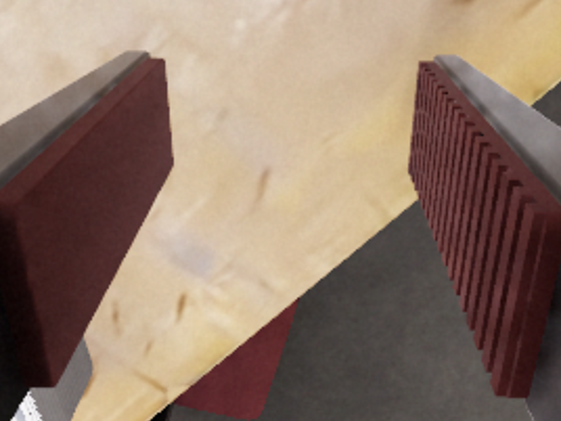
<question>Figure out whether the surface at [149, 103] or the surface at [36, 135] is nearer the camera.
1. the surface at [36, 135]
2. the surface at [149, 103]</question>
<answer>1</answer>
<question>closer to camera: the surface at [68, 315] or the surface at [446, 262]?
1. the surface at [446, 262]
2. the surface at [68, 315]</question>
<answer>2</answer>
<question>Need depth of the surface at [417, 101] from the camera.
1. 5.7 centimetres
2. 12.0 centimetres
3. 52.5 centimetres
4. 25.1 centimetres</question>
<answer>2</answer>
<question>What depth does the camera see the surface at [145, 114] at?
1. 49.4 centimetres
2. 22.9 centimetres
3. 4.9 centimetres
4. 10.6 centimetres</question>
<answer>4</answer>
<question>The surface at [128, 93] is how far from the camera?
1. 15.0 centimetres
2. 23.2 centimetres
3. 9.7 centimetres
4. 6.3 centimetres</question>
<answer>3</answer>
<question>How long would a straight line from the surface at [128, 93] to the surface at [446, 262] be?
1. 2.3 centimetres
2. 1.6 centimetres
3. 5.3 centimetres
4. 3.5 centimetres</question>
<answer>3</answer>
